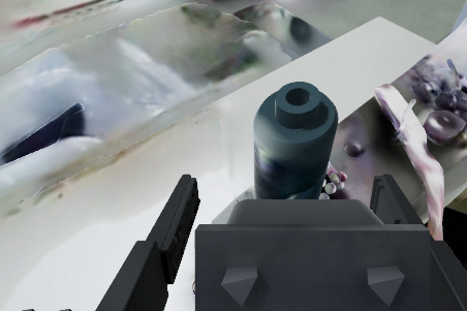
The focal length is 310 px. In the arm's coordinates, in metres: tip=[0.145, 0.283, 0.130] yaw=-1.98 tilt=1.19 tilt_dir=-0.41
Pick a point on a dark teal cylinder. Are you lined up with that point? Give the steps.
Dark teal cylinder: pixel (299, 165)
Going straight down, the gripper lands at: (283, 248)
Error right in the image ≈ 0.005 m
Error up in the image ≈ 0.008 m
Image right, in the arm's axes = (cos(yaw), sin(yaw)) = (cos(-1.98), sin(-1.98)) = (-0.398, -0.917)
Image up, in the arm's axes = (-sin(yaw), cos(yaw)) = (0.917, -0.398)
Move = error right * image right + error up * image up = 0.005 * (-0.398, -0.917) + 0.008 * (0.917, -0.398) = (0.005, -0.008) m
Target = tip + move = (0.145, 0.283) + (0.005, -0.008) = (0.150, 0.275) m
Distance to move = sqrt(0.005^2 + (-0.008)^2) = 0.009 m
Lined up (within 0.02 m)? 0.009 < 0.02, so yes
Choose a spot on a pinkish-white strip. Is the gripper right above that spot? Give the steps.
Pinkish-white strip: pixel (436, 181)
Going straight down, the gripper lands at: (283, 248)
Error right in the image ≈ 0.100 m
Error up in the image ≈ 0.040 m
Image right, in the arm's axes = (cos(yaw), sin(yaw)) = (cos(-1.98), sin(-1.98)) = (-0.398, -0.917)
Image up, in the arm's axes = (-sin(yaw), cos(yaw)) = (0.917, -0.398)
Move = error right * image right + error up * image up = 0.100 * (-0.398, -0.917) + 0.040 * (0.917, -0.398) = (-0.003, -0.108) m
Target = tip + move = (0.145, 0.283) + (-0.003, -0.108) = (0.142, 0.175) m
Distance to move = sqrt((-0.003)^2 + (-0.108)^2) = 0.108 m
Lined up (within 0.02 m)? 0.108 >= 0.02, so no
